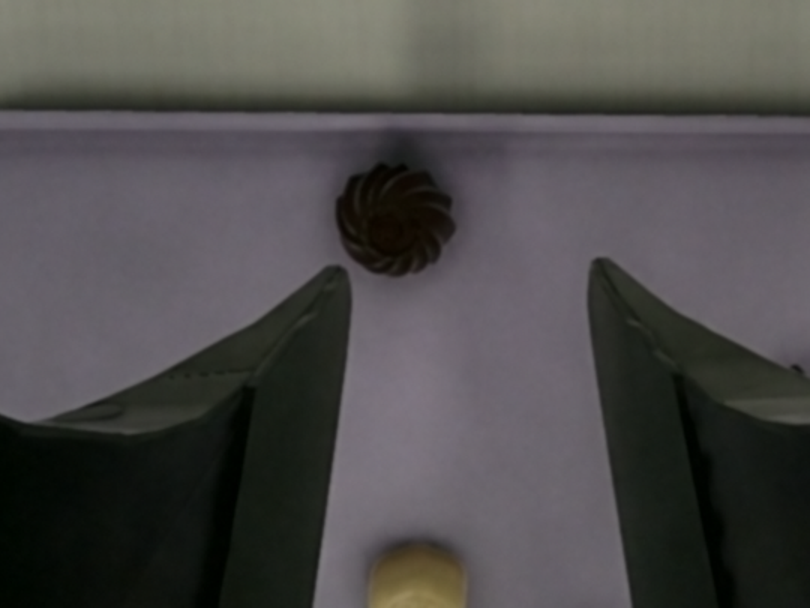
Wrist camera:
Q1. Teleop here, how wide is the dark round chocolate at (389,219) so I can set the jaws?
(A) 0.029 m
(B) 0.017 m
A1. A

Q2. Quick one: depth of the dark round chocolate at (389,219)?
(A) 0.101 m
(B) 0.183 m
A2. B

